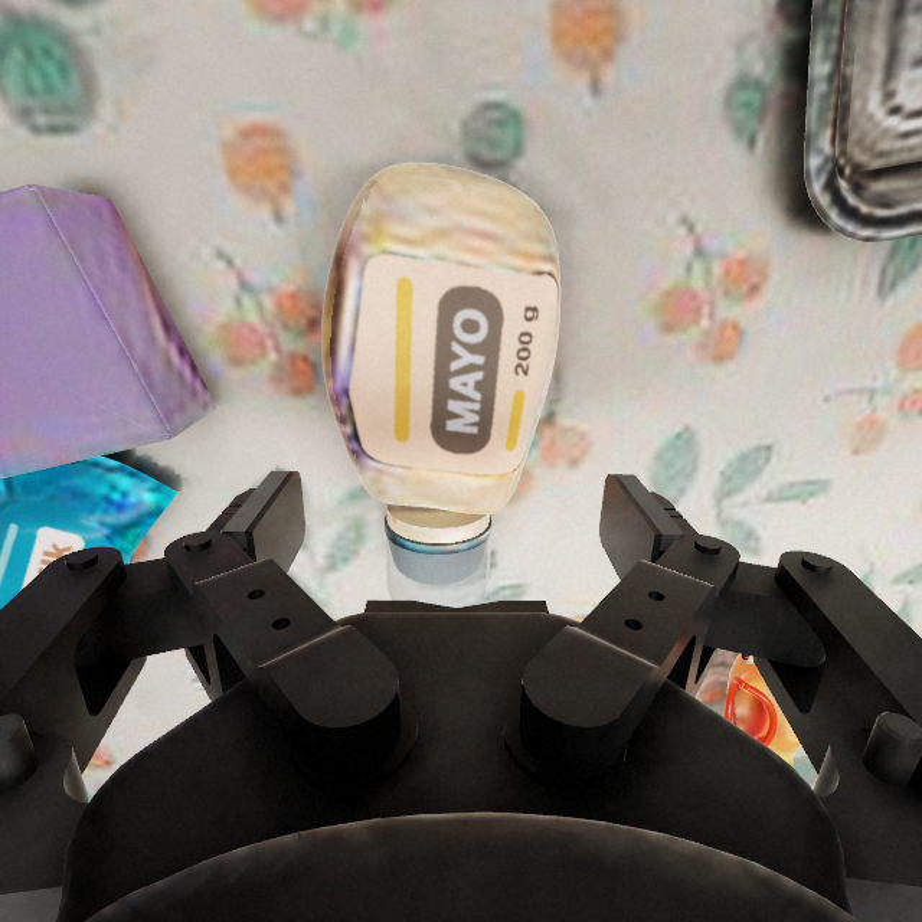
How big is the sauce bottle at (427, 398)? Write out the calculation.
Actual size ≈ 12.2 cm
Edges: (404, 537), (466, 168)
Size in pixels = √((466 − 404)² + (537 − 168)²) = 374 px
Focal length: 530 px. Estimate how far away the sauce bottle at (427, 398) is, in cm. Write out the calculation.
Depth = focal length × actual size ÷ size in pixels = 530 × 12.2 ÷ 374 = 17.3 cm
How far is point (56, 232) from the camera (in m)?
0.152
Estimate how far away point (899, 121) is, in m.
0.184
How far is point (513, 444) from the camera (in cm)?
18.5
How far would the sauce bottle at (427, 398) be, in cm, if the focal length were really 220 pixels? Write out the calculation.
Depth = focal length × actual size ÷ size in pixels = 220 × 12.2 ÷ 374 = 7.2 cm
